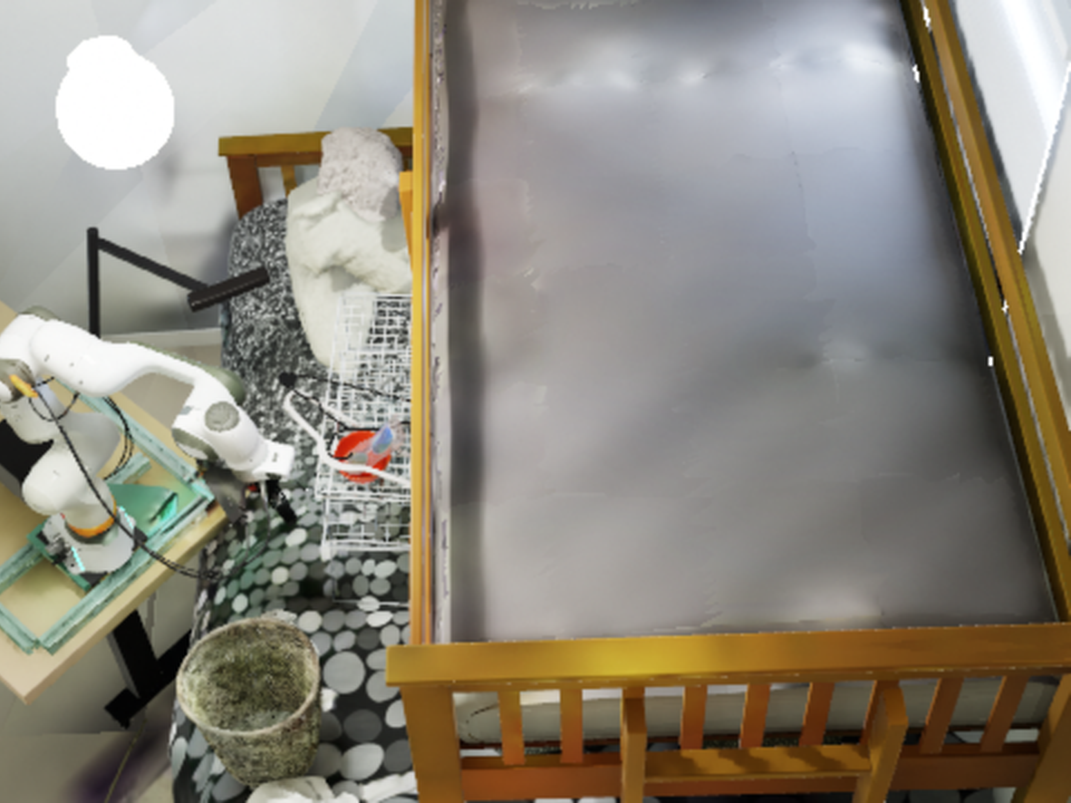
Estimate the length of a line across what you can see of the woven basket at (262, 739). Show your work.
Real span ≈ 26.7 cm
Edges: (187, 716), (320, 687)
Span in the image = sqrt((320 - 187)^2 + (716 - 687)^2) = 136 px
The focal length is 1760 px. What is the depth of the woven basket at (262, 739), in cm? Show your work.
Distance = focal length * real span / span in the image = 1760 * 26.7 / 136 = 345.5 cm
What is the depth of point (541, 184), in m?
3.372
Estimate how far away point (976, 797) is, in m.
3.483
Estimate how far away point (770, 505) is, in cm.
287.5
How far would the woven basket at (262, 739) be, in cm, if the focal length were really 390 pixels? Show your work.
Distance = focal length * real span / span in the image = 390 * 26.7 / 136 = 76.6 cm
